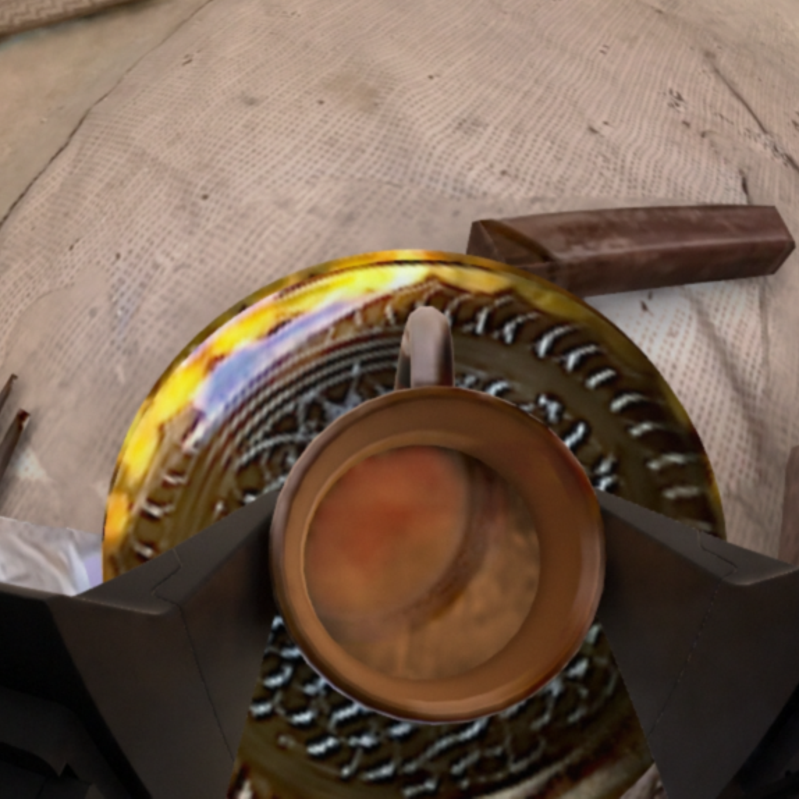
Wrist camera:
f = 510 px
Operator: Tell me which way, left or right, the TCP should go for the dark reddish-brown bar located at (611, 238).
Robot: right
Operator: How big a vertical shift, in the gripper's own frame, aims the gripper at the dark reddish-brown bar located at (611, 238)?
Robot: 6.4 centimeters up
Operator: Would moving the gripper 9 centimeters in its pointing direction leave it still before the dark reddish-brown bar located at (611, 238)?
Robot: yep
